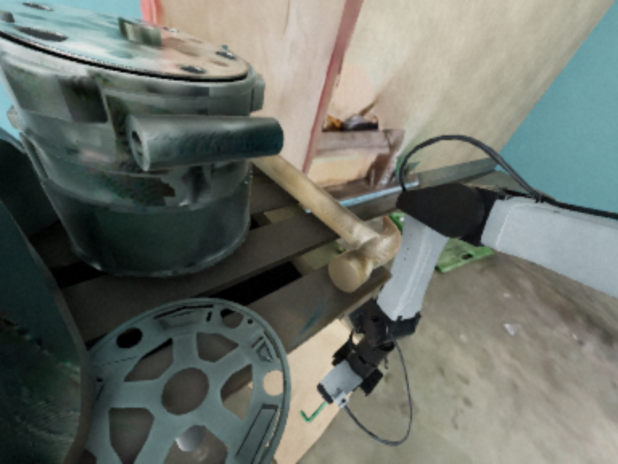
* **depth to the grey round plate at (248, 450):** 11 centimetres.
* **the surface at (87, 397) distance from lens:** 11 centimetres.
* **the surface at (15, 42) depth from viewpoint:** 9 centimetres.
